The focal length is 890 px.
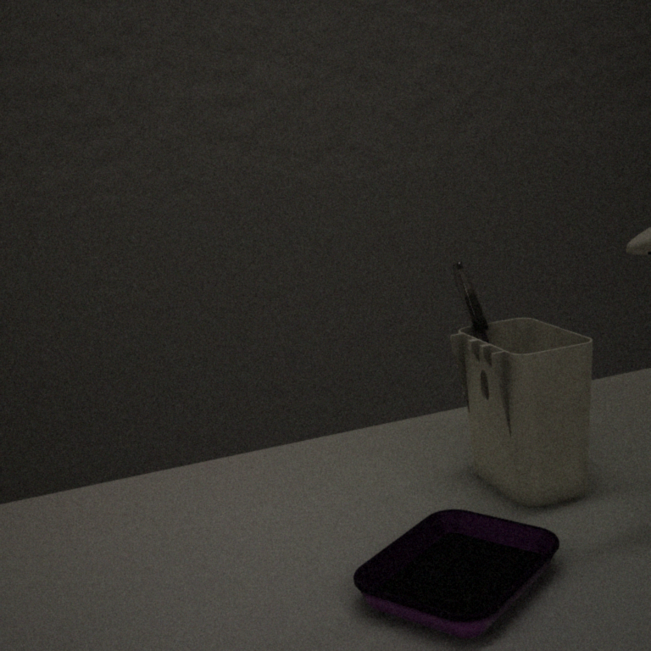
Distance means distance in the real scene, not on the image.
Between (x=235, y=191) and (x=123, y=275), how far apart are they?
0.184 meters

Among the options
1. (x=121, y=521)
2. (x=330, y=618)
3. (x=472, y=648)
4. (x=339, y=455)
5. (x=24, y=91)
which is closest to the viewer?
(x=472, y=648)

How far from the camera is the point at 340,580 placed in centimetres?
52.7

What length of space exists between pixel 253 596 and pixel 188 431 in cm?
71.3

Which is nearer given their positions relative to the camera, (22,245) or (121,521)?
(121,521)

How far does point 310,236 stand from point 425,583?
2.532ft

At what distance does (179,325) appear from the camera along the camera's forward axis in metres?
1.184

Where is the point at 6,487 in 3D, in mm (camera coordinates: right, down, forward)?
(-413, 210, 1150)

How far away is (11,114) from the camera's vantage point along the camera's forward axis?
106.9 centimetres

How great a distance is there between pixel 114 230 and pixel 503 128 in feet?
1.879

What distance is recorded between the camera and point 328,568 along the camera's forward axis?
0.542 m

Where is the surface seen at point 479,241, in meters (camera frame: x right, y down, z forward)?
(0.226, -0.124, 1.308)

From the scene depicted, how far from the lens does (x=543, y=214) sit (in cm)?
133.6

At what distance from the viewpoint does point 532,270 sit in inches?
53.05

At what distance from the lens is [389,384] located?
4.277 ft

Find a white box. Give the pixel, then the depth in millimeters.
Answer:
(503, 399), 583 millimeters

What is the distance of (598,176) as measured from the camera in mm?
1354

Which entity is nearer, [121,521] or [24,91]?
[121,521]
